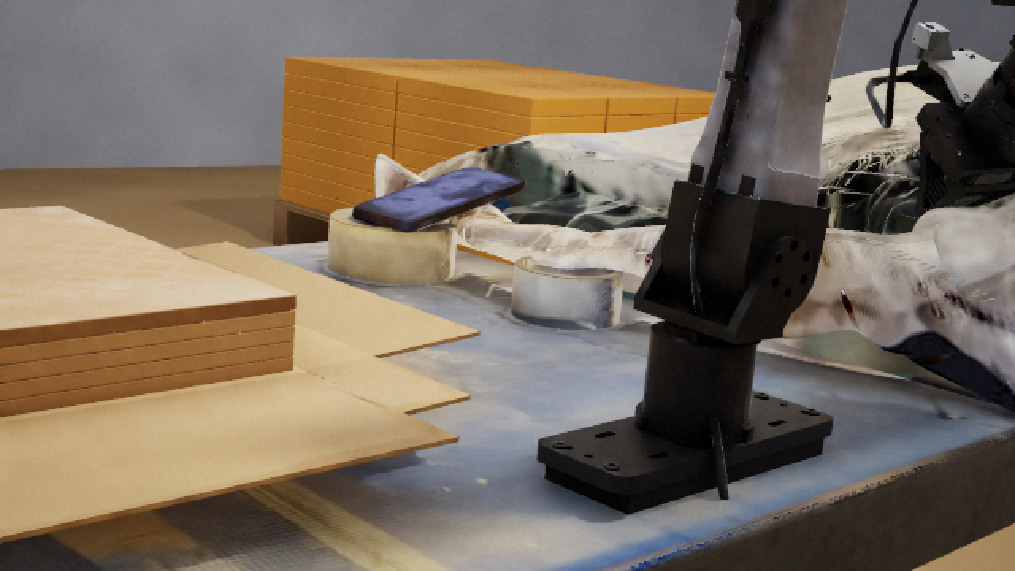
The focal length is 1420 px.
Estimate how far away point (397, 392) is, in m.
0.813
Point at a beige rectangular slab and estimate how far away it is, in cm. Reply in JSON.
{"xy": [61, 281], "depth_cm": 82.3}
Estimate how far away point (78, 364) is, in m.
0.747
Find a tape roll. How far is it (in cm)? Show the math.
Location: (390, 260)
Endpoints: (328, 240), (455, 258)
Size in pixels = √((455 − 328)² + (258 − 240)²) = 128 px
Real size ≈ 11.4 cm
Distance = focal length × real size / size in pixels = 1420 × 11.4 / 128 = 126.5 cm
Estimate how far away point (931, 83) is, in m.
1.085
